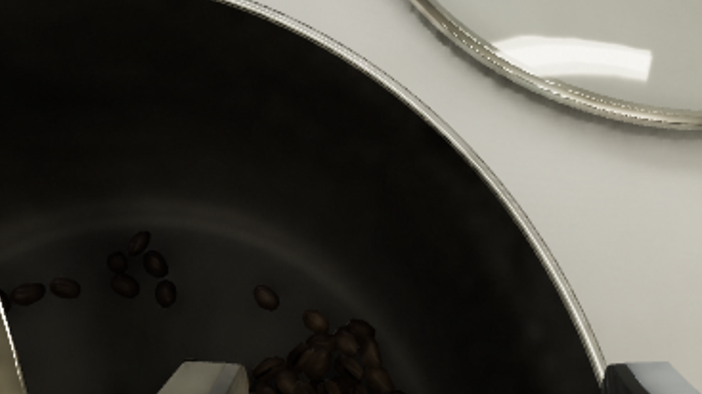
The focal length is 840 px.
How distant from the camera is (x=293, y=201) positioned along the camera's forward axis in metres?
0.262

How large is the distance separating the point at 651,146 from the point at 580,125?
25 mm

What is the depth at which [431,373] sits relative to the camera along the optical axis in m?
0.251

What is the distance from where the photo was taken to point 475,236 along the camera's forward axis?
0.630ft

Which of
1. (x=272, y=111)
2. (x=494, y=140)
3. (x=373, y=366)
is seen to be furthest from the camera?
(x=494, y=140)

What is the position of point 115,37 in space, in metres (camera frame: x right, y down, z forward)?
(-0.057, -0.039, 0.207)

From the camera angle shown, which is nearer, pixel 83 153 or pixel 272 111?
pixel 272 111

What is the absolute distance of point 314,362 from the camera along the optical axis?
9.90 inches

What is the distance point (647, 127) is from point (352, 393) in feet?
0.440

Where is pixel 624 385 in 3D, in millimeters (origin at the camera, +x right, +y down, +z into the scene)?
(27, 19, 81)

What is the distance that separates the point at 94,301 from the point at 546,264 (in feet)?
0.522

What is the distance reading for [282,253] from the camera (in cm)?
26.7

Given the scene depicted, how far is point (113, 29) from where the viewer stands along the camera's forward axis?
0.667 ft

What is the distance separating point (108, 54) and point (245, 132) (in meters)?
0.047

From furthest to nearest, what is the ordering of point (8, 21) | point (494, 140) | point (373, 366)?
point (494, 140), point (373, 366), point (8, 21)

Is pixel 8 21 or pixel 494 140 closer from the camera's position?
pixel 8 21

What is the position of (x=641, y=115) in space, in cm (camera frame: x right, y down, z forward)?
(9.5, -2.7, 27.0)

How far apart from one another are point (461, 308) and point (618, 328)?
6.0 cm

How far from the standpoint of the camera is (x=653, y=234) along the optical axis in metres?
0.270

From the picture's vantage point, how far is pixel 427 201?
0.679ft

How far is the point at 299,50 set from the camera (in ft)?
0.601

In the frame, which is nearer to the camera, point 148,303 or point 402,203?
point 402,203

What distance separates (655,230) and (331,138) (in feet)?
0.390
